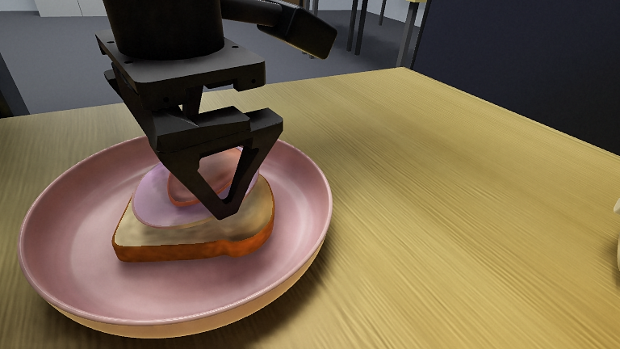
The point at <73, 184> is how far from the camera? I need it in cm. Answer in a sentence. -> From the lens, the point at <73, 184> is about 23.9 cm away.
Depth estimate for the point at <279, 147>, please. I need it in cm. Answer in a sentence. -> Looking through the camera, the point at <279, 147> is about 30.0 cm away.
checking depth order, the point at <168, 98> or the point at <183, 287> nearer the camera? Answer in a sentence. -> Of the point at <168, 98> and the point at <183, 287>, the shallower in depth is the point at <168, 98>.
10 cm: is the point at <107, 309> farther than that from the camera? -> Yep.
What's the distance from my viewpoint to the point at <127, 98>? I need it in cm. Answer in a sentence. -> The camera is separated from the point at <127, 98> by 17.0 cm.
Give me the range from the camera to the point at <162, 60>. I need it in cm. Answer in a sentence. -> The depth at the point at <162, 60> is 15.7 cm.
The point at <279, 147> to the point at <73, 184>, how far? I need it in cm. Answer in a sentence. -> The distance from the point at <279, 147> to the point at <73, 184> is 16.7 cm.
